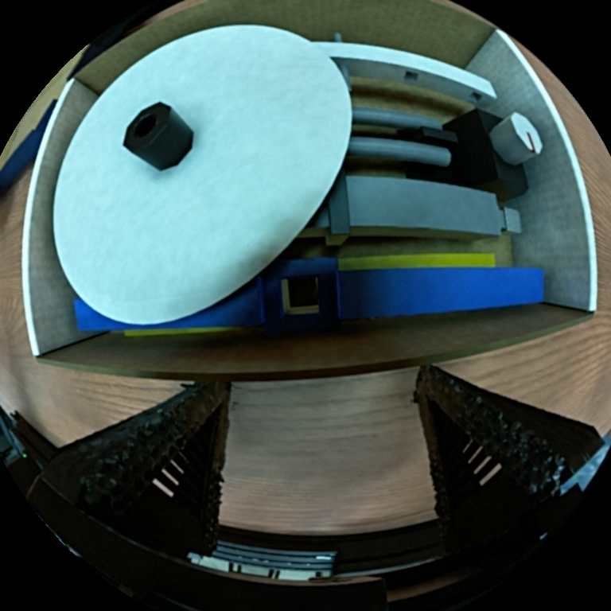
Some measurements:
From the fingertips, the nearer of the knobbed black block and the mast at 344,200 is the mast.
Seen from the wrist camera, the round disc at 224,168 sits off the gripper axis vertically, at 0.082 m up.
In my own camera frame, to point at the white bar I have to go up.
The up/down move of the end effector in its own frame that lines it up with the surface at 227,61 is 0.138 m up.
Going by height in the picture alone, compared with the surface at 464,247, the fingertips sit lower.
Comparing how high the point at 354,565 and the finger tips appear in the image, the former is lower.
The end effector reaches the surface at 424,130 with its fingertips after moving 0.043 m right, 0.108 m up and 0.031 m forward.
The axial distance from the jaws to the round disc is 0.009 m.
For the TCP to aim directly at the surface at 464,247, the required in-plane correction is 0.073 m right and 0.054 m up.
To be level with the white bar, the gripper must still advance 0.034 m.
